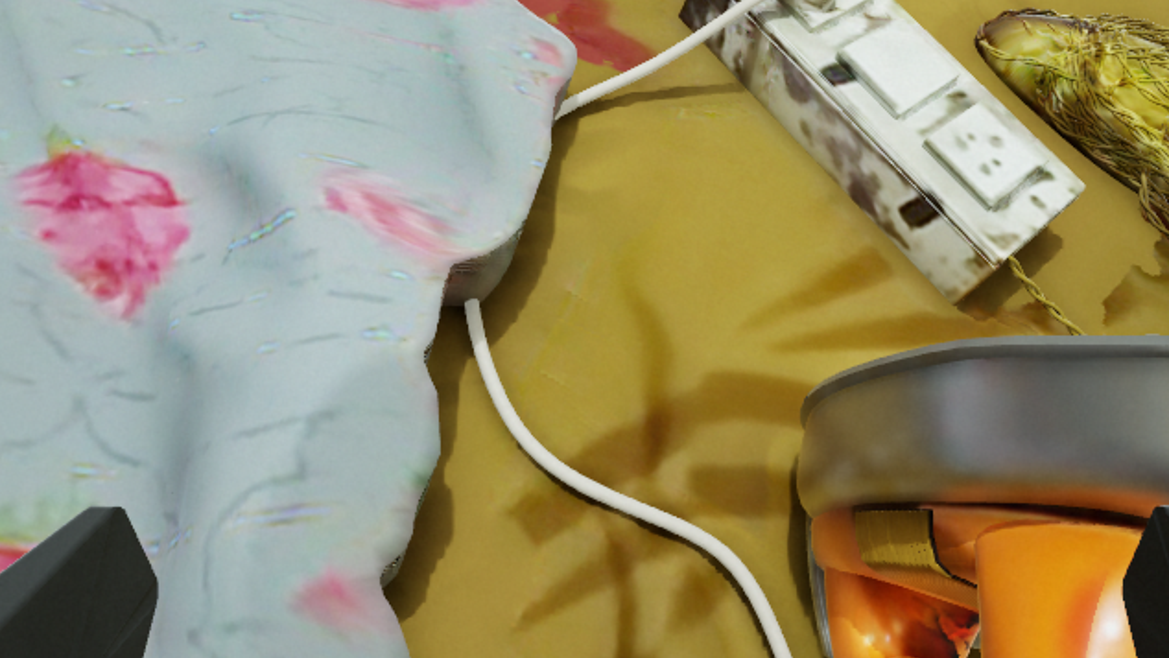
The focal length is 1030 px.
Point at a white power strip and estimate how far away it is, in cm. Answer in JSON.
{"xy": [830, 98], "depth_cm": 51.5}
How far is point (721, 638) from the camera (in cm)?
39.3
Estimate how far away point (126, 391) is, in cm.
37.7
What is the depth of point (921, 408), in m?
0.298
